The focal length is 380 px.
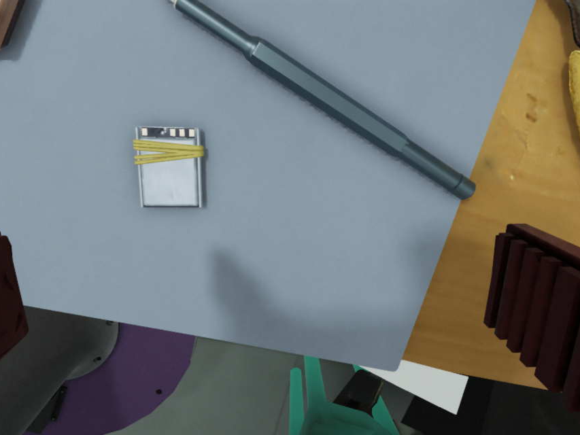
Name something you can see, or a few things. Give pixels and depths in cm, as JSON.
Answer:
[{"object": "yellow rubber bands", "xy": [180, 152], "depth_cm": 14.3}, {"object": "silver battery", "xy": [177, 189], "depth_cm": 14.7}, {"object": "precision screwdriver", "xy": [331, 101], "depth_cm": 14.0}]

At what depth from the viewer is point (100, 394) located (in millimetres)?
784

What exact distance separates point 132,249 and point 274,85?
0.287 ft

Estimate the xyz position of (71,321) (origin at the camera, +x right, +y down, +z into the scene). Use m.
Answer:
(-0.377, 0.179, 0.655)

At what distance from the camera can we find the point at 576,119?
154 mm

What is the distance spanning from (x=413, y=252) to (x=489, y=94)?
7.2cm

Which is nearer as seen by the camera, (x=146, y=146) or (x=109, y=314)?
(x=146, y=146)

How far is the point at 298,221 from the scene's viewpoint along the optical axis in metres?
0.160

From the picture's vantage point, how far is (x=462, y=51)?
15.0cm

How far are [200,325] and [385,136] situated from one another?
11.2cm

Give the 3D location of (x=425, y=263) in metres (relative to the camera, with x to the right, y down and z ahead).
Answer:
(0.061, 0.021, 0.170)

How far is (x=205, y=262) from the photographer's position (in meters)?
0.160

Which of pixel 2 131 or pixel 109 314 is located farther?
pixel 109 314

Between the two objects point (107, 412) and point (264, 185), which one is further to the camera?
point (107, 412)

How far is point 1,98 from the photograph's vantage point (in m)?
0.138

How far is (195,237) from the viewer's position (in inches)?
6.20

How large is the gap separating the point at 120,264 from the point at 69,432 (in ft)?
2.850

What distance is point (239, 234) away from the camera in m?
0.159
